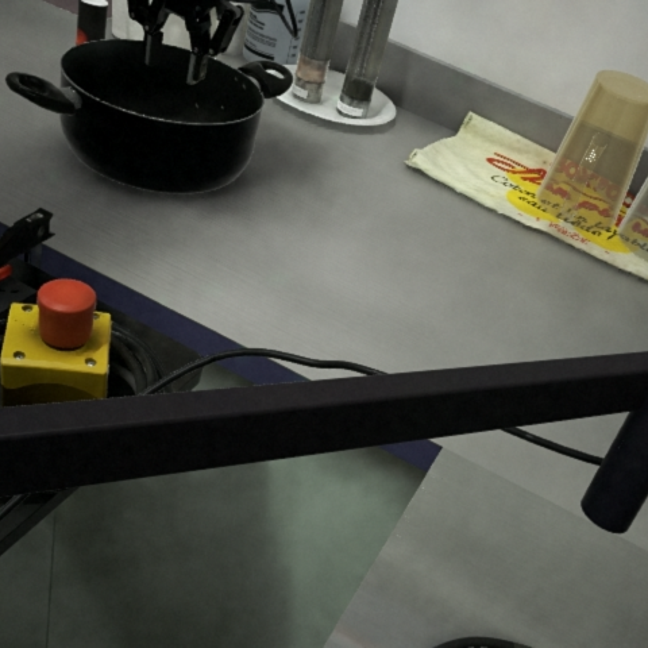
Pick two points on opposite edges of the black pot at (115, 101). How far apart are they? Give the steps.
Physical span ~ 26.6 cm
Edge pixels: (17, 94), (256, 133)
Span in pixels = sqrt((256 - 17)**2 + (133 - 94)**2) = 242 px
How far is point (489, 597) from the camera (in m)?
0.66
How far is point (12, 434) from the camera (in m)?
0.28
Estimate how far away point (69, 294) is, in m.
0.59
